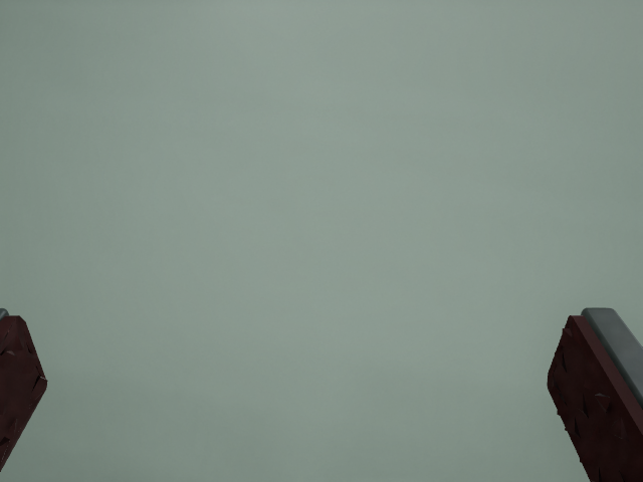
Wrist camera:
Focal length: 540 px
Query: Camera distance of pixel (596, 467) (cm)?
Result: 7.7 cm
Query: What depth would a depth sensor at the camera report for pixel (2, 390) (cm)?
Result: 8.0 cm
Query: What's the camera's distance to pixel (605, 442) (cm)?
Result: 7.5 cm
Query: Distance from pixel (596, 467) to pixel (1, 321) (cm)?
Result: 9.2 cm
